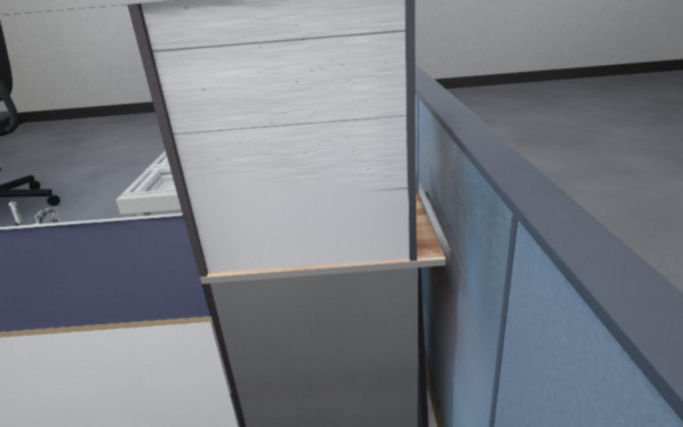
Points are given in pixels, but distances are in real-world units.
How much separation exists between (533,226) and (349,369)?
19.47 inches

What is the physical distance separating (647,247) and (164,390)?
5.359 feet

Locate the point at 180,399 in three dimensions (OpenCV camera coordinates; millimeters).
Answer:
(-297, 343, 818)

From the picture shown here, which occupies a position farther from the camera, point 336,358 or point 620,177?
point 620,177

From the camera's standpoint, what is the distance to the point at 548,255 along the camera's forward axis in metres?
0.386

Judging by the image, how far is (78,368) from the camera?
77.8cm

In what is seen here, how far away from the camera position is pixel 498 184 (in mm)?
500

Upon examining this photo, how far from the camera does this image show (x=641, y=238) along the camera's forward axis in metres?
1.647

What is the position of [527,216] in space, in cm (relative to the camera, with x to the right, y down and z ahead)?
(17.9, 0.3, 42.8)

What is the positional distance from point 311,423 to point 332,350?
18.9 centimetres

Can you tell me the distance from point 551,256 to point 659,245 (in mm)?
1554

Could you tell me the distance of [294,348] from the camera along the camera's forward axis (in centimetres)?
77.0

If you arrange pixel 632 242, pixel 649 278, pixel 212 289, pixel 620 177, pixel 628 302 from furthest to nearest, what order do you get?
pixel 620 177
pixel 632 242
pixel 212 289
pixel 649 278
pixel 628 302

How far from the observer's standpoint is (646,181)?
2.075 metres

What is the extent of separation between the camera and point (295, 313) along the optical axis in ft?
2.416

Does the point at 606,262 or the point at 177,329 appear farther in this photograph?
the point at 177,329

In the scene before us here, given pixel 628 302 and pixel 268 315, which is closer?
pixel 628 302

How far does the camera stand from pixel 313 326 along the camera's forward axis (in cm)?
75.0

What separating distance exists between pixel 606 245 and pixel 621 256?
0.019m

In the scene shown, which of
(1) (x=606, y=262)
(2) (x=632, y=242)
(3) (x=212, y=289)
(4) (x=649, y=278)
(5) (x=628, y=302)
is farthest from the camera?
(2) (x=632, y=242)

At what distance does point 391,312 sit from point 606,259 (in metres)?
0.426

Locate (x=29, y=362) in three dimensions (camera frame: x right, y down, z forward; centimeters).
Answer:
(-53.9, 25.8, 76.9)

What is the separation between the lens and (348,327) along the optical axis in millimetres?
753
